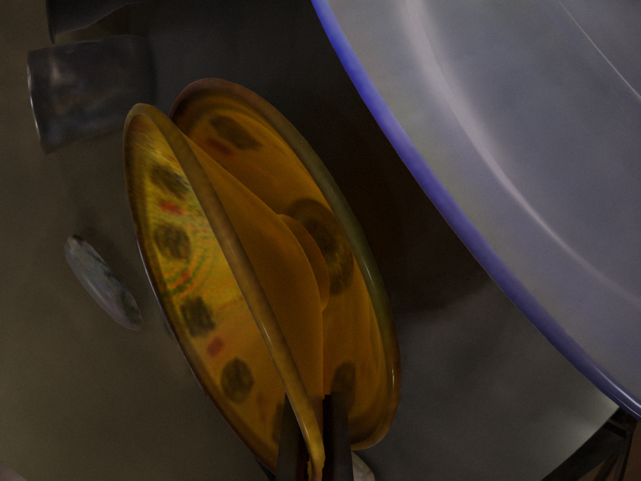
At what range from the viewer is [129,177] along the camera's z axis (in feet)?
0.588

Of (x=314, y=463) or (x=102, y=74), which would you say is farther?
(x=102, y=74)

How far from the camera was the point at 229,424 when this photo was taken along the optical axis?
19.6 cm

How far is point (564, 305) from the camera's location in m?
0.044

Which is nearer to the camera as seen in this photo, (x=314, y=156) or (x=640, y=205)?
(x=640, y=205)

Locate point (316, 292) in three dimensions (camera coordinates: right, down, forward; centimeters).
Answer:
(-0.2, 2.3, 14.0)

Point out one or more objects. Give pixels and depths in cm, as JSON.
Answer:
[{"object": "grey metal container", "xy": [97, 69], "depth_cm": 31.3}, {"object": "yellow patterned bowl", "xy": [250, 288], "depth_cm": 6.9}]

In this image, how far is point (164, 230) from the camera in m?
0.210

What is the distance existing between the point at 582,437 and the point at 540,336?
7.4 cm

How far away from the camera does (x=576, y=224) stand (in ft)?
0.153

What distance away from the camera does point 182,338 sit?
0.232 m

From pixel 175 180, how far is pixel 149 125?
59mm

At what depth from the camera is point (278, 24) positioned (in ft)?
0.561

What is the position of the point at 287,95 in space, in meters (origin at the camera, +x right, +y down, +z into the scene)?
(-0.022, -0.093, 0.191)

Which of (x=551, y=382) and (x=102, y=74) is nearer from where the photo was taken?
(x=551, y=382)

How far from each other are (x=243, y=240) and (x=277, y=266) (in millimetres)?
21

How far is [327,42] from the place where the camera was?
15.1 cm

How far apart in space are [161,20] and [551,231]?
1.479ft
